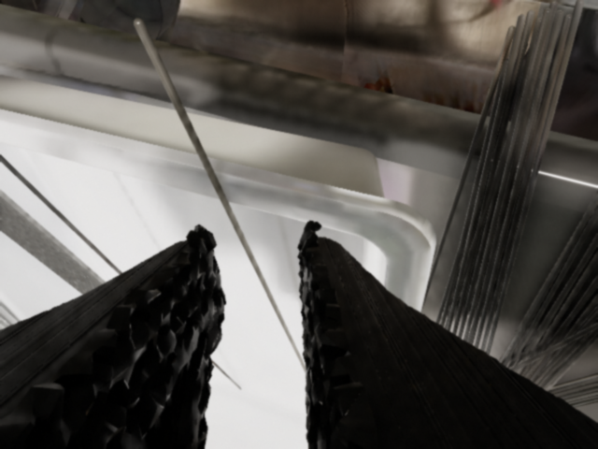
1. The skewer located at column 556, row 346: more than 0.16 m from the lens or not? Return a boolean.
true
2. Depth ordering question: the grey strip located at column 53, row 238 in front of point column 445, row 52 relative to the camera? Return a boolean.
true
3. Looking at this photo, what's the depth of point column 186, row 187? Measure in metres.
about 0.152 m
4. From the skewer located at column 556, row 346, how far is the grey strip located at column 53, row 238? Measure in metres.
about 0.250 m
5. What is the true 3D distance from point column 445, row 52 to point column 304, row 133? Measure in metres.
about 0.269 m
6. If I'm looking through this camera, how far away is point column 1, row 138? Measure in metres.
about 0.174 m
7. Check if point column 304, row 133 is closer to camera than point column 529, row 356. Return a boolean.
true
